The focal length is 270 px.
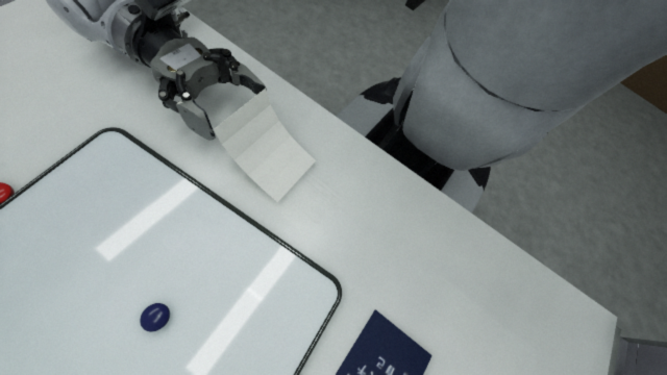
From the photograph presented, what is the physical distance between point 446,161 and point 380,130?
21.62 inches

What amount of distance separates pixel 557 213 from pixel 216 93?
1.708 metres

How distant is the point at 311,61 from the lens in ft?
4.915

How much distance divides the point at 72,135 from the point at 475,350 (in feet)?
2.102

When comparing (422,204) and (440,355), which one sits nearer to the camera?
(440,355)

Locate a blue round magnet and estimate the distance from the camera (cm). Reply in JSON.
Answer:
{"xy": [149, 317], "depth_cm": 30.4}

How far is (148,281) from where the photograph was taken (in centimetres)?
32.6

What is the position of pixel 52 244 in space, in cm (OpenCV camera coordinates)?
(-34.0, 6.9, 32.3)

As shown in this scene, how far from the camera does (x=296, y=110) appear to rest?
463mm

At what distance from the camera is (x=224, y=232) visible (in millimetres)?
363

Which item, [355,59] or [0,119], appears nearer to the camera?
[0,119]

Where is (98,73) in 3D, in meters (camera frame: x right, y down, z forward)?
(-0.372, -0.181, 0.422)

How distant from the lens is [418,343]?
358mm

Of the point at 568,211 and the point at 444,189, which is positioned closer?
the point at 444,189

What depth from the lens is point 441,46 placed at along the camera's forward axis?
0.346 meters

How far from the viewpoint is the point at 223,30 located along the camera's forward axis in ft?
4.819

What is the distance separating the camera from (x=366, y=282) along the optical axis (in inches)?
14.79

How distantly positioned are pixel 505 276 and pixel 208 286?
43.5cm

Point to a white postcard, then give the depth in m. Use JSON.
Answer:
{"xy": [269, 158], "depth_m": 0.399}
